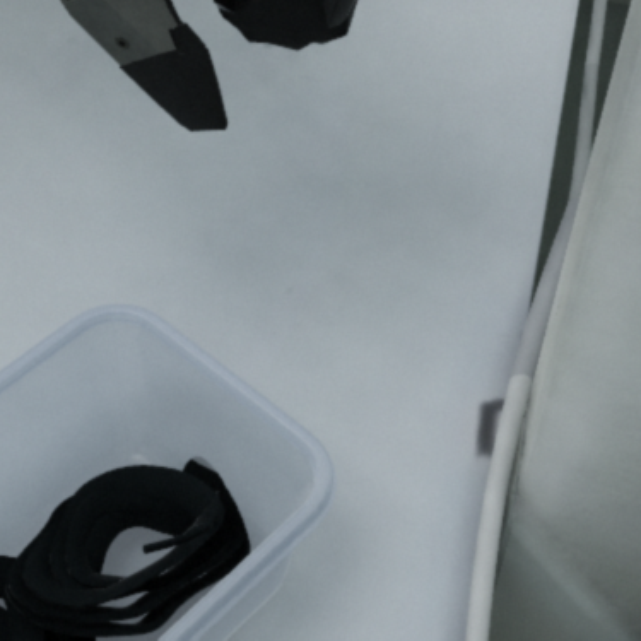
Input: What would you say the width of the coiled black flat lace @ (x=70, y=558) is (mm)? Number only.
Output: 46
